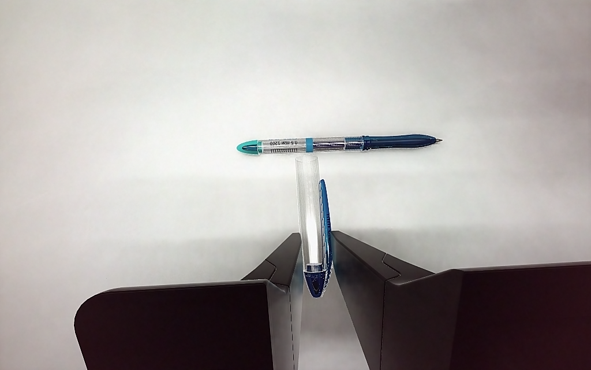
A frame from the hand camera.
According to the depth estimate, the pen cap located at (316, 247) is 0.10 m from the camera.
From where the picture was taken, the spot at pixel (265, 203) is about 0.15 m away.
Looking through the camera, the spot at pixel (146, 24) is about 0.17 m away.
